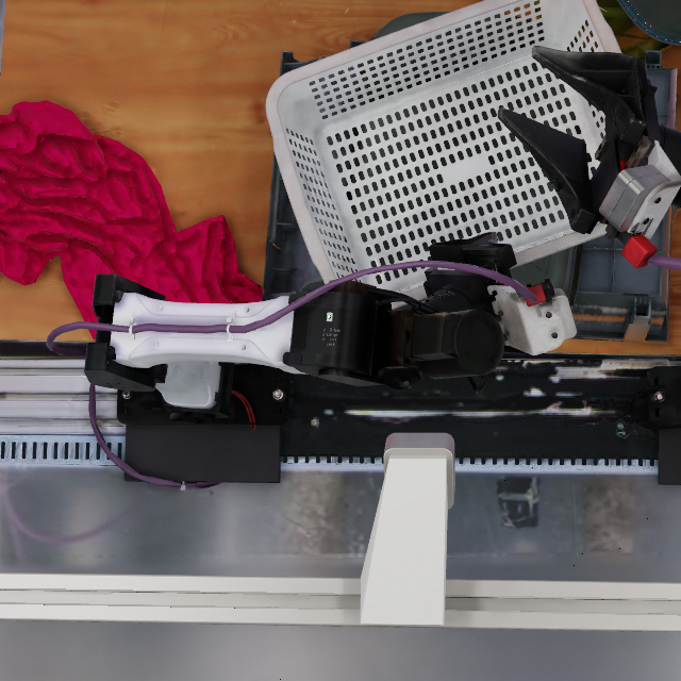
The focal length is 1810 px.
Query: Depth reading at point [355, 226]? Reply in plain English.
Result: I'd estimate 1.89 metres.
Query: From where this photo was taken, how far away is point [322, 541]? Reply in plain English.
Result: 2.07 metres or so.
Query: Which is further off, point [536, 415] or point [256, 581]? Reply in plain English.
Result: Point [536, 415] is deeper.
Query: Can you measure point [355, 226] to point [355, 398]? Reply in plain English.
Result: ~0.28 metres
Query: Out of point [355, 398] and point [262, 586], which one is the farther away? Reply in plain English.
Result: Point [355, 398], it's more distant.
